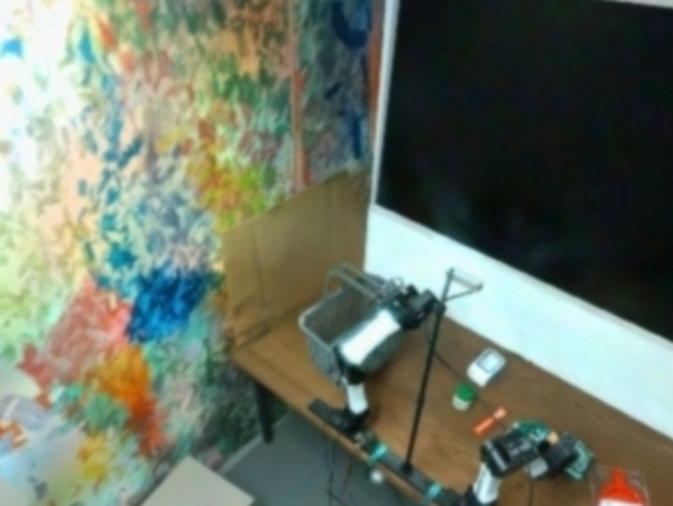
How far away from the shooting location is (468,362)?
6.883ft

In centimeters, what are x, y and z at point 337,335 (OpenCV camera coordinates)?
(0.1, 38.6, 213.2)

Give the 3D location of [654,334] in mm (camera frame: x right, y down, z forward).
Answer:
(1095, 309, 1762)

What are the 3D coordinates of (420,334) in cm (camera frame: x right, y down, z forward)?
(37.1, 39.3, 222.4)

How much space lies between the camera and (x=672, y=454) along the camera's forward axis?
69.83 inches

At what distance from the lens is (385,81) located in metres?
2.02

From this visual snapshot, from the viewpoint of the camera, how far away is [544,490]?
1643mm

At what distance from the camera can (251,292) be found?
199.6 cm

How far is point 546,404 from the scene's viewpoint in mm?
1938

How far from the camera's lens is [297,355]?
6.910 feet

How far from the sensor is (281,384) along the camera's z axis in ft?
6.50

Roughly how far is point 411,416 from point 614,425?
77.2 cm

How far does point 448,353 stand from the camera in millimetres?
2135
